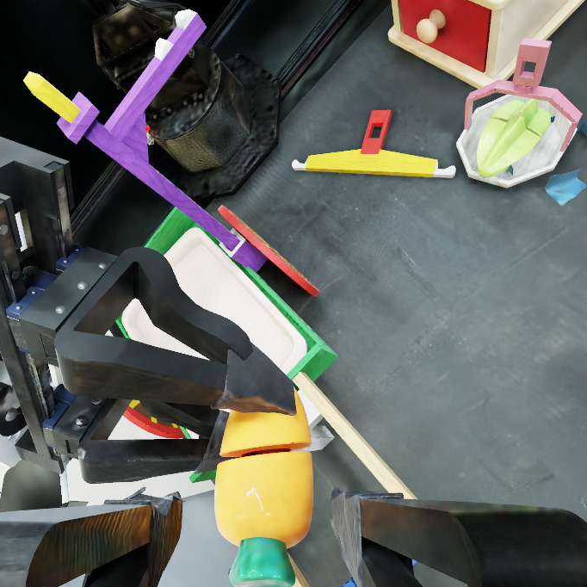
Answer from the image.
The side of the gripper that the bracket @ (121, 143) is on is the left.
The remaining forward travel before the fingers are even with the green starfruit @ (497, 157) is nine inches.
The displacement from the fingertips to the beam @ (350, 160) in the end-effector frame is four inches right, ten inches up and thirteen inches forward.
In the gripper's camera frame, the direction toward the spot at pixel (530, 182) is up.
